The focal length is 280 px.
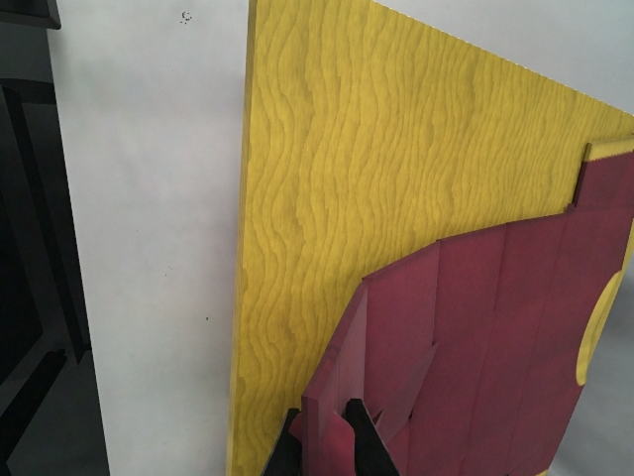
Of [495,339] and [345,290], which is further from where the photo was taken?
[495,339]

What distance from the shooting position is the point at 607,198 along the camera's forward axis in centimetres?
25.9

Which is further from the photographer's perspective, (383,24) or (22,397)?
(22,397)

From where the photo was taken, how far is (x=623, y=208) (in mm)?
277

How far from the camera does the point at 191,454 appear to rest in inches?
9.84

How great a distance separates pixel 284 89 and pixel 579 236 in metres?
0.293

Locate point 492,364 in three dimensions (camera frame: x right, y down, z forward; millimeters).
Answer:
(159, 114, 252)

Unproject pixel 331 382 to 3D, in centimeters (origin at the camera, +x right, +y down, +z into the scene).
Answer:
(0.4, 3.6, 7.0)

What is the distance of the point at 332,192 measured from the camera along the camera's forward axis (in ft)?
0.485

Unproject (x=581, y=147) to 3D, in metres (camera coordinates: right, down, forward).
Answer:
(0.218, -0.074, 0.230)

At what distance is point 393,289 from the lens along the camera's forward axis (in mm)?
142

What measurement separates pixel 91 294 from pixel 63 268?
61.4 centimetres

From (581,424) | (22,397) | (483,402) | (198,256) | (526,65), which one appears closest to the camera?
(198,256)

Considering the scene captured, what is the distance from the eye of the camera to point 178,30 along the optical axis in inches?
6.68

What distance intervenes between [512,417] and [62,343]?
2.759 feet

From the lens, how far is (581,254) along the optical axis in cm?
26.6

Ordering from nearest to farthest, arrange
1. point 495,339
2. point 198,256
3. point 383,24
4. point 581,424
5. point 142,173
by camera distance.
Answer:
point 383,24 → point 142,173 → point 198,256 → point 495,339 → point 581,424

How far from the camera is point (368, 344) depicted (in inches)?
5.33

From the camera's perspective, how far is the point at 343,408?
0.088 metres

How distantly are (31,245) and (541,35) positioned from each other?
2.873ft

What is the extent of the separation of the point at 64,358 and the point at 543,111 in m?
0.912

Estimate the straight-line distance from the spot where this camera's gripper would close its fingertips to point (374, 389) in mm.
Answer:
63

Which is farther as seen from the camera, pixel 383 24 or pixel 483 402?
pixel 483 402

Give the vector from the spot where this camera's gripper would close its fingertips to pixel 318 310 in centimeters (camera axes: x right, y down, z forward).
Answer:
(-0.2, -2.2, 7.3)

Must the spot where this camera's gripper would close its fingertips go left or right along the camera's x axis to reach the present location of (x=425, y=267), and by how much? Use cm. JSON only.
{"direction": "right", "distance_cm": 6.1}

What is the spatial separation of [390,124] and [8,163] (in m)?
0.711

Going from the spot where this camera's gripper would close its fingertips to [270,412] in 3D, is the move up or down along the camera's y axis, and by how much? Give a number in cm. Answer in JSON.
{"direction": "down", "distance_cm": 4.0}
